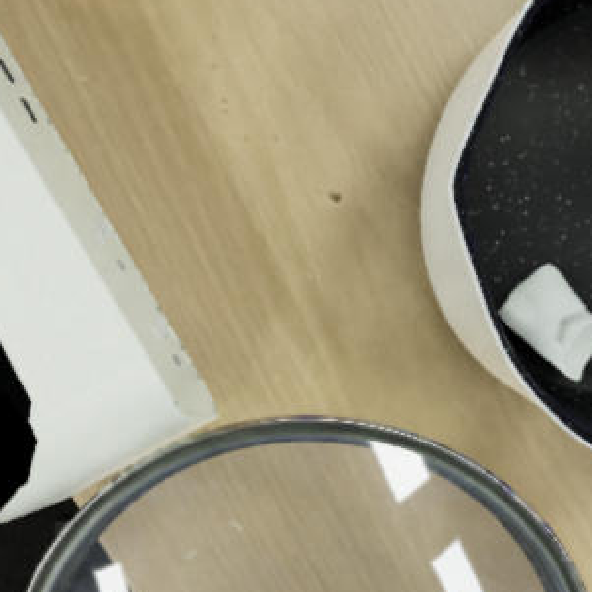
Input: What's the end-to-end length of the sachet @ (565, 341)? Roughly is fine.
Output: I'd say 0.04 m.
Input: Is the sachet @ (565, 341)'s width bigger than 0.04 m? Return a boolean.
Output: False
Input: camera to the sachet @ (565, 341) distance pls
Roughly is fine.
Output: Roughly 0.24 m from the viewpoint.
